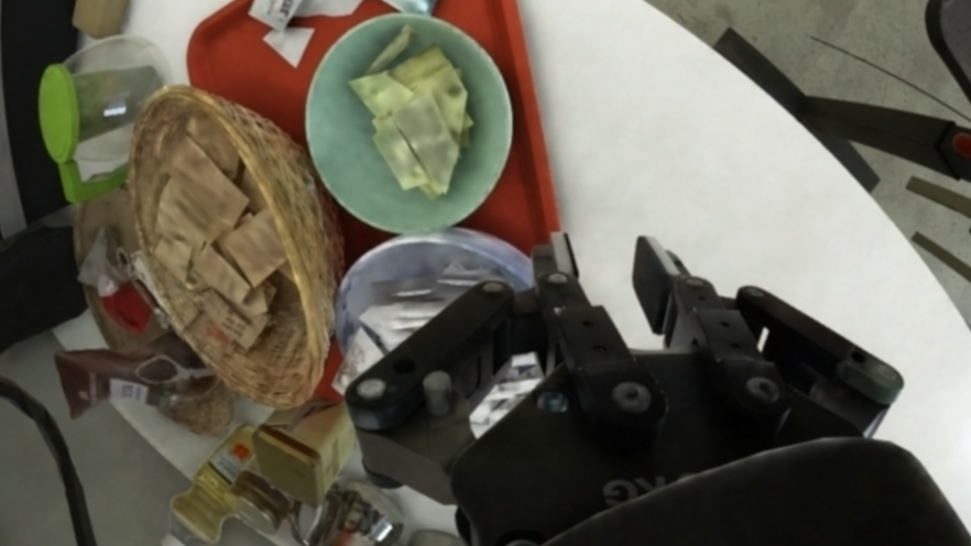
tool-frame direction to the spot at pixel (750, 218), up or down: down
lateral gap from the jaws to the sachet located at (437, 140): left 7.4 centimeters
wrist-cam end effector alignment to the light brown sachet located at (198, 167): left 24.5 centimeters, then up 2.6 centimeters
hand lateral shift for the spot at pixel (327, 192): left 15.5 centimeters
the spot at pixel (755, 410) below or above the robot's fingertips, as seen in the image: below
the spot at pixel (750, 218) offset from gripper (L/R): right 11.9 centimeters
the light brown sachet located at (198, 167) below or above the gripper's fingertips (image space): above
